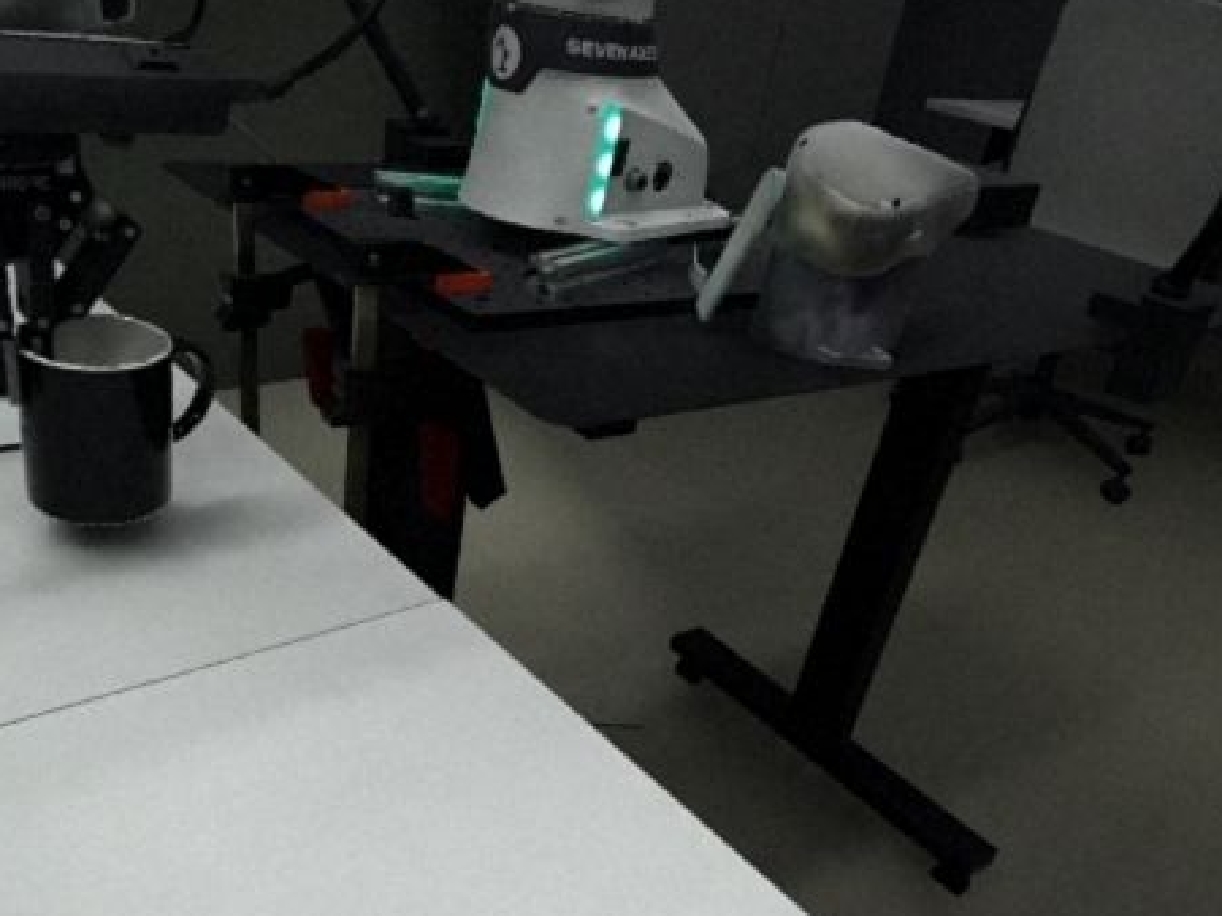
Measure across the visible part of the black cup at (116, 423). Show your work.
Actual span ≈ 12.3 cm
Opposite edges: (116, 315), (116, 525)
Span in the image = 525 - 315 = 210 px
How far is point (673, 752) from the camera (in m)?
1.699
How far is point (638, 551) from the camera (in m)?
2.226
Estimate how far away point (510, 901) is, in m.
0.457
